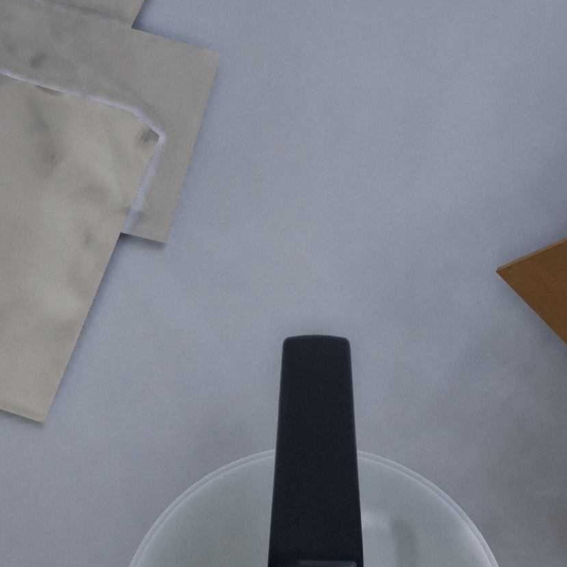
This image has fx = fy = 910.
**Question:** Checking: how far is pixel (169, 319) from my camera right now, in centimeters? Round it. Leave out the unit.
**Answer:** 29

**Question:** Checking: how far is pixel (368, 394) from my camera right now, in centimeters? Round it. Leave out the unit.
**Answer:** 30

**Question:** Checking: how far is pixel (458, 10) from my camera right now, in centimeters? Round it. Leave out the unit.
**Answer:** 26

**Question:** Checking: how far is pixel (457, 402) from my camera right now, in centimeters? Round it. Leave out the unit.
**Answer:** 30

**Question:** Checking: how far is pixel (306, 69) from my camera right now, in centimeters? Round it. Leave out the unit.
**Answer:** 27

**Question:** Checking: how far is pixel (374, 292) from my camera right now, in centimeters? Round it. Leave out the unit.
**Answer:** 29

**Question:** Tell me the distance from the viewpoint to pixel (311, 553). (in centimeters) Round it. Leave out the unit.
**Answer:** 18

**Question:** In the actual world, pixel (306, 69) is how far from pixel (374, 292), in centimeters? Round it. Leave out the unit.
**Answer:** 7

